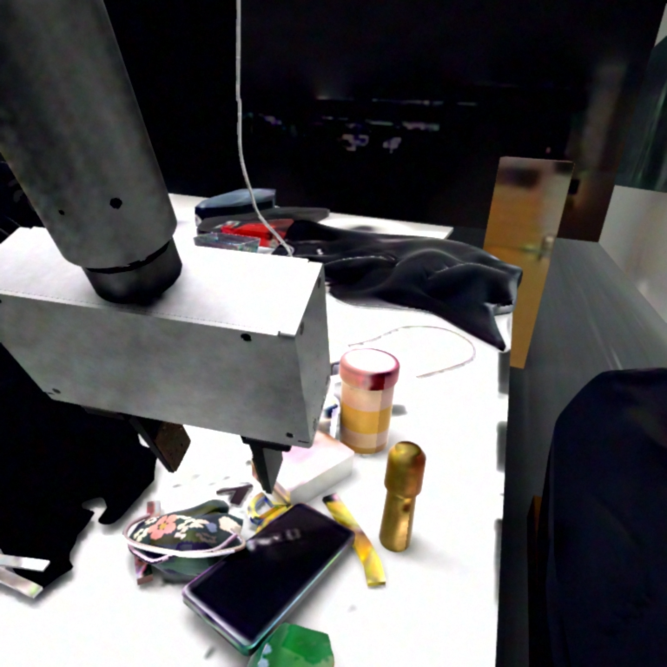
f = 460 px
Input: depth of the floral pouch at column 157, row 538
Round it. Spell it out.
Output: seventeen inches
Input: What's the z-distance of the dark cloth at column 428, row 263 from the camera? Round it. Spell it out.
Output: fifty-two inches
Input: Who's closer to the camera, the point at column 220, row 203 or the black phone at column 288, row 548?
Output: the black phone at column 288, row 548
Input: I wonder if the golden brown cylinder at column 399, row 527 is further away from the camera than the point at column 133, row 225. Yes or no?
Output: yes
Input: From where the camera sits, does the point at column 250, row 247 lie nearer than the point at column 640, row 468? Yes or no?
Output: no
